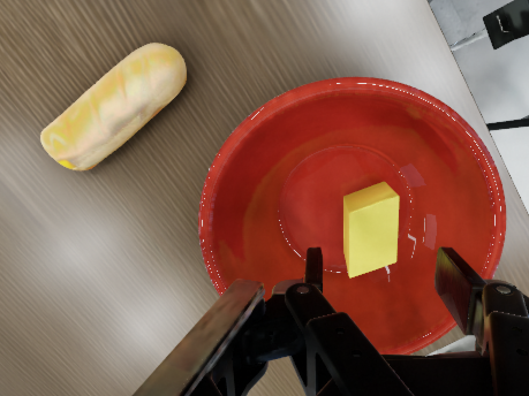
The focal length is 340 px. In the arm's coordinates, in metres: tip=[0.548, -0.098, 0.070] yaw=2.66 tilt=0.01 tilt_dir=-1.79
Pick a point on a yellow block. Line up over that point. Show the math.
Yellow block: pixel (362, 215)
Going straight down, the gripper lands at: (369, 243)
Gap right in the picture ≈ -0.005 m
Gap up in the picture ≈ 0.016 m
Picture right, in the arm's axes = (cos(yaw), sin(yaw)) = (cos(2.66), sin(2.66)) = (-0.886, 0.463)
Picture up, in the arm's axes = (-sin(yaw), cos(yaw)) = (-0.463, -0.886)
Move = gap right × picture right + gap up × picture up = -0.005 × (-0.886, 0.463) + 0.016 × (-0.463, -0.886) = (-0.003, -0.016) m
Target = tip + move = (0.548, -0.098) + (-0.003, -0.016) = (0.545, -0.114) m
Length of the move = √((-0.003)² + (-0.016)²) = 0.016 m
Lined up to begin with (within 0.02 m)? 0.016 < 0.02, so yes
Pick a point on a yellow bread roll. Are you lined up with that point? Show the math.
Yellow bread roll: pixel (140, 91)
Going straight down, the gripper lands at: (369, 243)
Gap right in the picture ≈ -0.126 m
Gap up in the picture ≈ 0.082 m
Picture right, in the arm's axes = (cos(yaw), sin(yaw)) = (cos(2.66), sin(2.66)) = (-0.886, 0.463)
Picture up, in the arm's axes = (-sin(yaw), cos(yaw)) = (-0.463, -0.886)
Move = gap right × picture right + gap up × picture up = -0.126 × (-0.886, 0.463) + 0.082 × (-0.463, -0.886) = (0.074, -0.131) m
Target = tip + move = (0.548, -0.098) + (0.074, -0.131) = (0.622, -0.229) m
Length of the move = √(0.074² + (-0.131)²) = 0.150 m
Lined up (within 0.02 m)? 0.150 ≥ 0.02, so no
